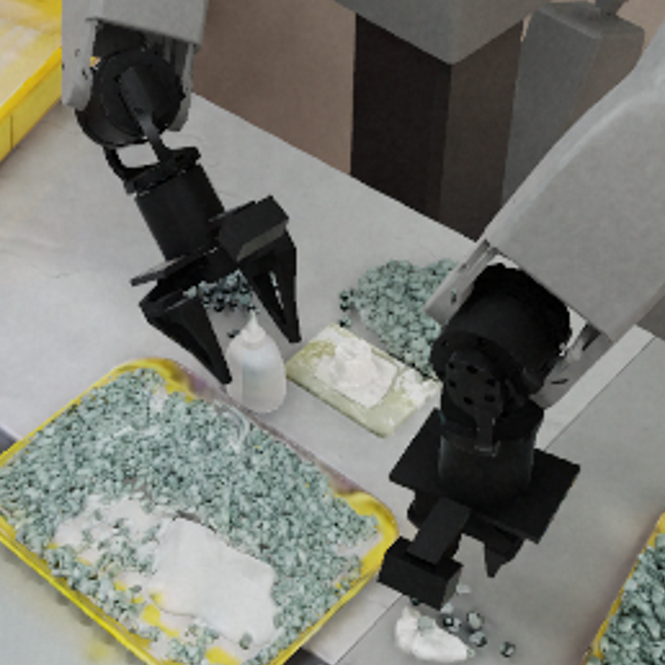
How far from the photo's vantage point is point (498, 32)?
144.6cm

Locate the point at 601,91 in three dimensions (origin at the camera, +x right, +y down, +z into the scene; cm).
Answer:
(29.2, -26.3, 175.3)

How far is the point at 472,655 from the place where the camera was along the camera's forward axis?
1053mm

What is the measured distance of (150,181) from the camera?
1.12 m

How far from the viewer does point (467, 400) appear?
0.90 meters

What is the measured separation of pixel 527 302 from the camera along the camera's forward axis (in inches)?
35.25

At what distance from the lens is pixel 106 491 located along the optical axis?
113.4 cm

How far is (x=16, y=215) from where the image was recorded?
1.35 m

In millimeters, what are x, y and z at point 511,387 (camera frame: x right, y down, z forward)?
(99, 31, 885)

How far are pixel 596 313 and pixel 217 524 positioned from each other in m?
0.36

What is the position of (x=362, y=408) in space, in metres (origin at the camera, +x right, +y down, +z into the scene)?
(0.022, 0.058, 1.196)

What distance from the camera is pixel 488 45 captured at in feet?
4.88

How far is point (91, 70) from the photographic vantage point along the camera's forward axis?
1.15m
